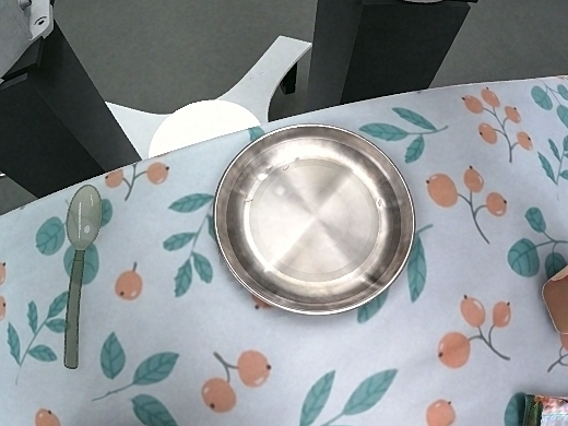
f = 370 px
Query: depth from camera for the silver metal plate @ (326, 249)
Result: The silver metal plate @ (326, 249) appears at a camera distance of 252 millimeters.
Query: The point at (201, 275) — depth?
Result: Relative to the camera, the point at (201, 275) sits at a depth of 246 millimeters.
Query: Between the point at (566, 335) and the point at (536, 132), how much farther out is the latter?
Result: Measured from the camera, the point at (536, 132) sits behind the point at (566, 335) by 64 millimeters.
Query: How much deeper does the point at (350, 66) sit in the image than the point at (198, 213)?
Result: The camera's distance to the point at (350, 66) is greater than its distance to the point at (198, 213) by 182 millimeters.
